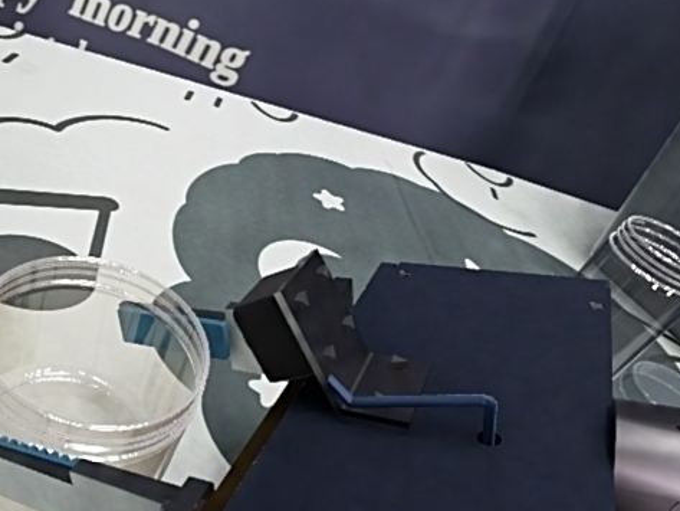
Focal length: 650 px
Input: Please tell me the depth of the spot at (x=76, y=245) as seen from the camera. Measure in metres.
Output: Looks like 0.342 meters.
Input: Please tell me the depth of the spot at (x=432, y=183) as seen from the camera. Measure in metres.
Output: Looks like 0.617 meters.
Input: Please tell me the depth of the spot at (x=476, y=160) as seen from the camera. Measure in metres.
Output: Looks like 0.717 meters.
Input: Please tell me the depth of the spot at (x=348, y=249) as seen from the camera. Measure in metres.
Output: Looks like 0.465 meters.
